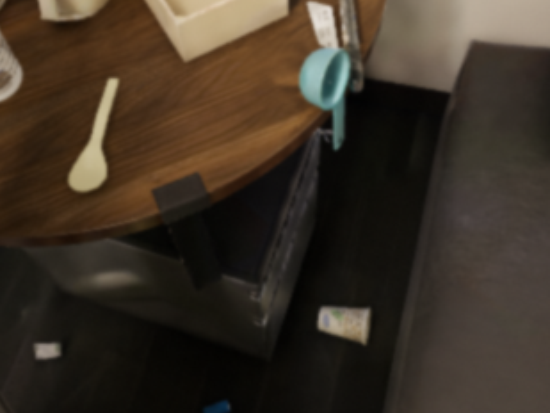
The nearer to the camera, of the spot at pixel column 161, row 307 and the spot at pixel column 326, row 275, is the spot at pixel column 161, row 307.
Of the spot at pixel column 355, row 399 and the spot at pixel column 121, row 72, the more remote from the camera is the spot at pixel column 355, row 399.
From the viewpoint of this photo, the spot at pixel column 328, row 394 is 1.54m away.
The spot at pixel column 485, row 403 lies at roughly 1.17m from the camera.
